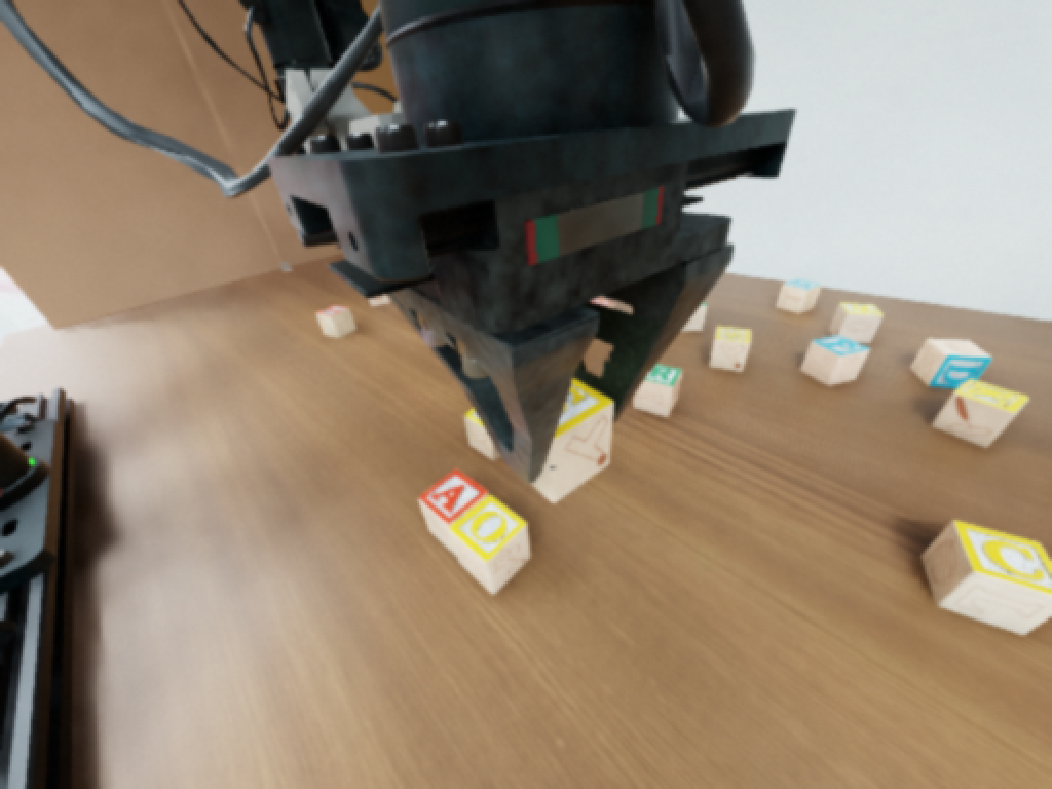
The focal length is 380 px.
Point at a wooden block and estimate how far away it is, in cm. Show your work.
Location: (942, 362)
Endpoints: (951, 339), (951, 388)
Size in pixels = 388 - 339 = 49 px
Actual size ~ 4.0 cm
Distance from the camera = focal length * actual size / size in pixels = 380 * 4.0 / 49 = 31.0 cm
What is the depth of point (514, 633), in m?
0.181
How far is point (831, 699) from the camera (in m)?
0.152
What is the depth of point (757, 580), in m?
0.193
